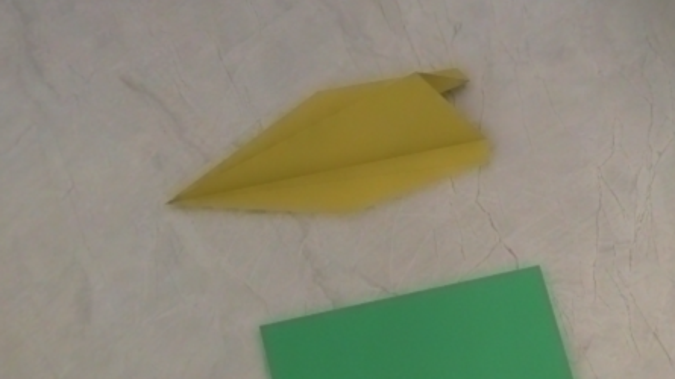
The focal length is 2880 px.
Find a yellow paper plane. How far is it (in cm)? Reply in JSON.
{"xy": [364, 129], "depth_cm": 193.5}
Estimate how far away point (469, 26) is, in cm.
201.5
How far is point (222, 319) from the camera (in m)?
1.900
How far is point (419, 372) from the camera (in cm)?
187.9
